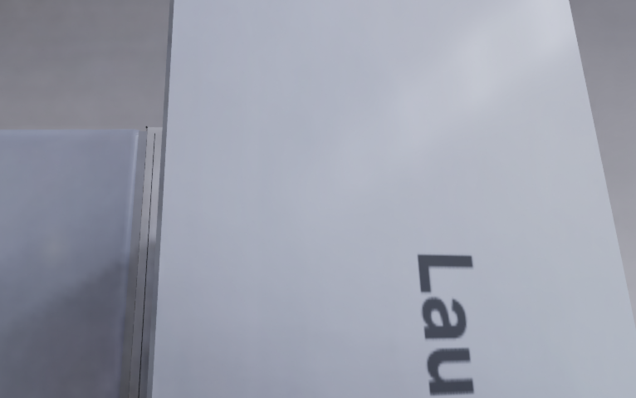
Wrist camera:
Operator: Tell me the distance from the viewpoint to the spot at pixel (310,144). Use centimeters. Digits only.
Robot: 9.6
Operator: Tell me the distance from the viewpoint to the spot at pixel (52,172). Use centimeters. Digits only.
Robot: 20.6
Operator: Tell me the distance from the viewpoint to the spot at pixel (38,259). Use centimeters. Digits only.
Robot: 19.7
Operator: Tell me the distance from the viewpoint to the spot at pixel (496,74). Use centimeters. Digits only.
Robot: 11.1
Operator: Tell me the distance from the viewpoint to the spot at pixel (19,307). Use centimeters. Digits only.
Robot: 19.2
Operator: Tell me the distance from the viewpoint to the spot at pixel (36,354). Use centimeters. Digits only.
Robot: 18.8
